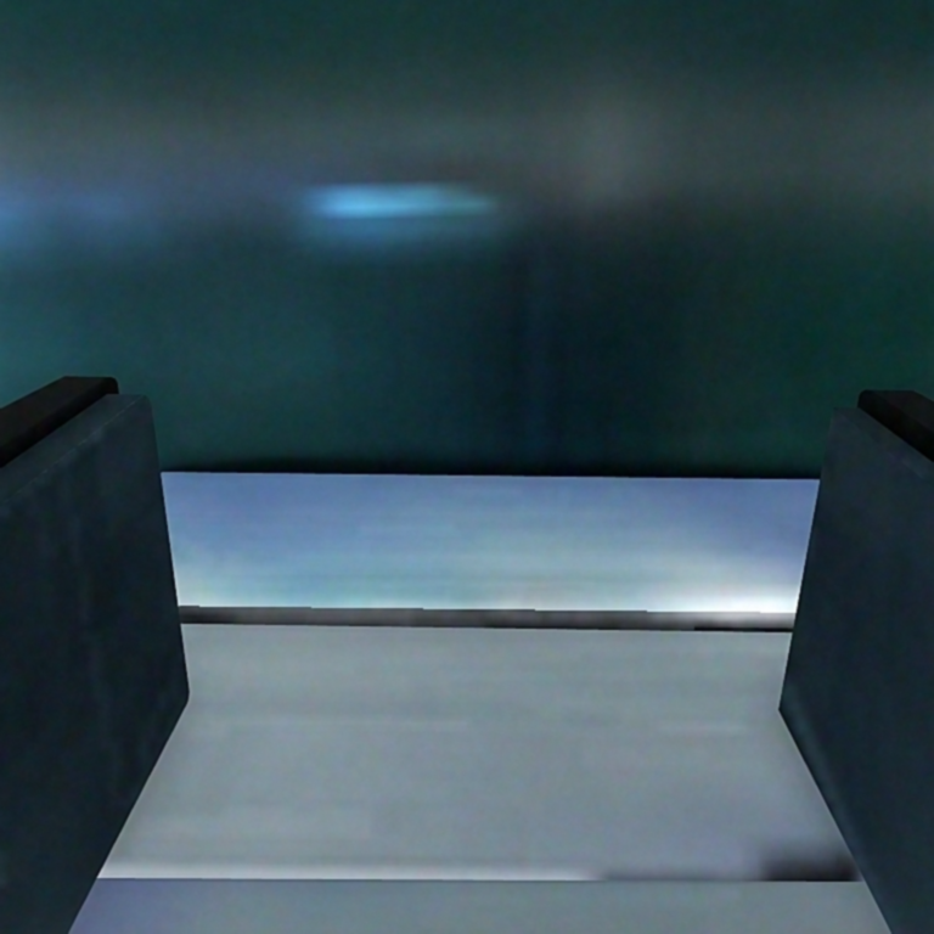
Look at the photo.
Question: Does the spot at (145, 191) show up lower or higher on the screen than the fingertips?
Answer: Higher.

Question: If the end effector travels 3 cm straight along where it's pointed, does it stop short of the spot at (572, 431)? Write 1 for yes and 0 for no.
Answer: 1

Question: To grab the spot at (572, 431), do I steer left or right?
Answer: Right.

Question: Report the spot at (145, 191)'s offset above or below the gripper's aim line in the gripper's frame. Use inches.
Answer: Up by 1.0 in.

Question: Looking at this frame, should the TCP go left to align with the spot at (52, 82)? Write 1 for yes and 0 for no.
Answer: 1

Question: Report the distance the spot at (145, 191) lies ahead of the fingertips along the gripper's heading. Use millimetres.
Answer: ~43 mm.

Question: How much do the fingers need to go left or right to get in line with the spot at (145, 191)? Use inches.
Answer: Left by 1.6 in.

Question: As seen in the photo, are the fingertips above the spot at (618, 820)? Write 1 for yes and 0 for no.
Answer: 1.

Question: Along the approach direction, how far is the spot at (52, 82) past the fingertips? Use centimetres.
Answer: ~4.2 cm.

